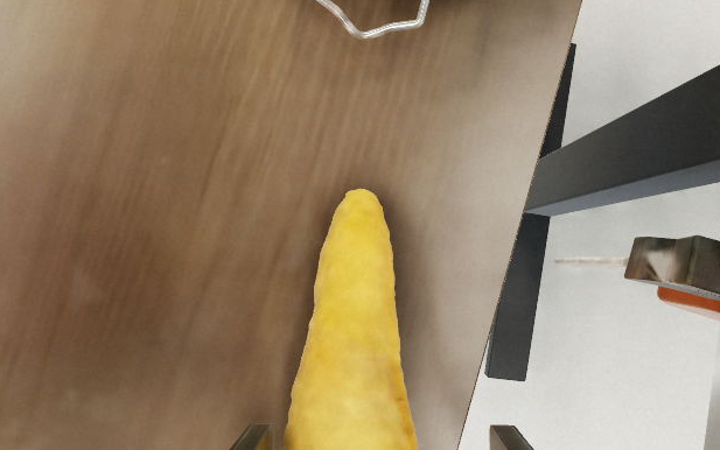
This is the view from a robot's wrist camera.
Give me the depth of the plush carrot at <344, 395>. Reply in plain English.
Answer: The range from the camera to the plush carrot at <344, 395> is 14.1 cm.
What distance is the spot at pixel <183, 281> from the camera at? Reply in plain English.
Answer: The spot at pixel <183, 281> lies at roughly 17.6 cm from the camera.
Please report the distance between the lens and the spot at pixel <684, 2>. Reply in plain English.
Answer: Relative to the camera, the spot at pixel <684, 2> sits at a depth of 91.4 cm.
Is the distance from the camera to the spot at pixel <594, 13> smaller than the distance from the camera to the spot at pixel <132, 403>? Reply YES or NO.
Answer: NO
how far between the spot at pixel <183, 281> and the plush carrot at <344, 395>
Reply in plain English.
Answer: Straight-line distance, the spot at pixel <183, 281> to the plush carrot at <344, 395>: 7.1 cm.
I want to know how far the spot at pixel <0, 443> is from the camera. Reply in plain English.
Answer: The spot at pixel <0, 443> lies at roughly 17.4 cm from the camera.
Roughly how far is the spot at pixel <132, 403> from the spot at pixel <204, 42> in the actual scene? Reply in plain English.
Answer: The actual distance between the spot at pixel <132, 403> and the spot at pixel <204, 42> is close to 12.5 cm.
